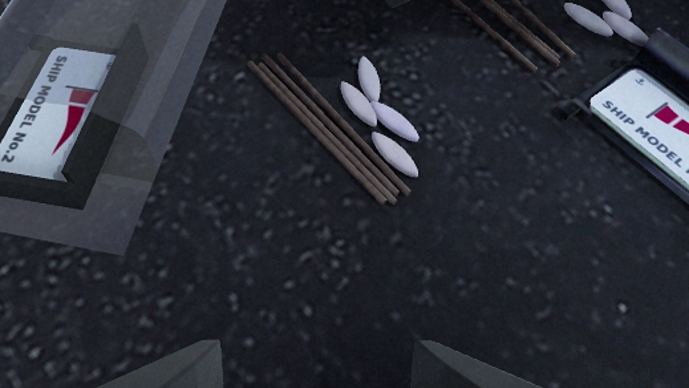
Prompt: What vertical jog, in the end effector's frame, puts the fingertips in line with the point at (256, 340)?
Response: down: 28 millimeters

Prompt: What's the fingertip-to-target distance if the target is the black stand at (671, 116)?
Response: ~164 millimeters

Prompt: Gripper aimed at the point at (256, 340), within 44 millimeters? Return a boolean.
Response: true

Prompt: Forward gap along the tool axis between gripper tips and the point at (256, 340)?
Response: ~58 millimeters

